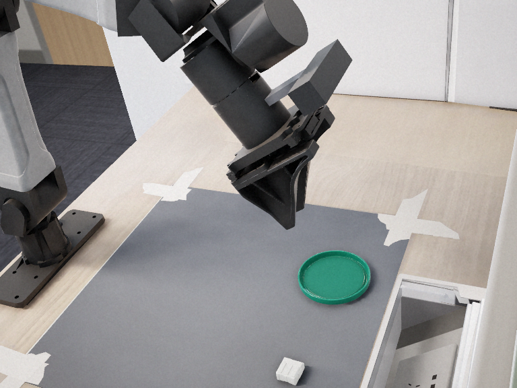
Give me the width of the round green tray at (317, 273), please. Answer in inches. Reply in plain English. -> Something like 3.6 in.
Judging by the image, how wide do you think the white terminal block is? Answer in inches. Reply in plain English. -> 1.0 in wide.
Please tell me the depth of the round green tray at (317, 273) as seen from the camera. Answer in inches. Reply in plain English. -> Around 30.5 in.
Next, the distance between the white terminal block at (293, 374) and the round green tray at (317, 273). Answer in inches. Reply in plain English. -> About 6.5 in apart.
